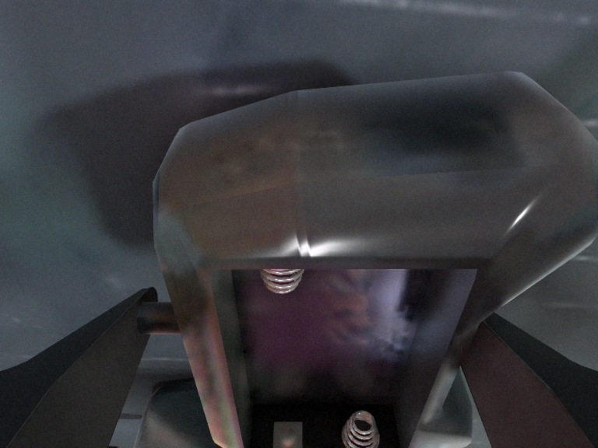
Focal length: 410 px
Tell me how far into the scene the dark hollow casing @ 320,342 sits, measured from the camera. Answer: 3.0 inches
From the camera, how far is the surface at 235,348? Answer: 2.7 inches
Depth of the surface at 283,334 from the viewer? Answer: 3.0 inches
Estimate depth: the surface at 415,409. Answer: 2.9 inches
I'd like to know how much farther the surface at 416,355 is than the surface at 195,243 from where the camera is. Answer: 1.0 inches
